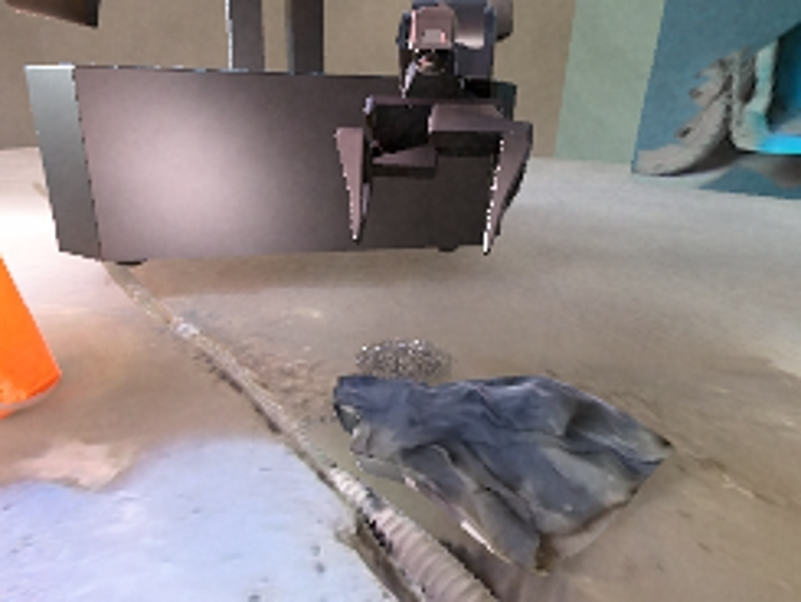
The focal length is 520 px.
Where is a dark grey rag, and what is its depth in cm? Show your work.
Position in the image: (567, 479)
Edges: (390, 376), (613, 517)
Span in the image = √((613 − 390)² + (517 − 376)²) = 264 px
Physical span ≈ 16.5 cm
Depth = focal length × physical span / span in the image = 520 × 16.5 / 264 = 32.5 cm
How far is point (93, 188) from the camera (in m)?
0.58
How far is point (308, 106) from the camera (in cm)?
60.3
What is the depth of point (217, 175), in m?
0.60
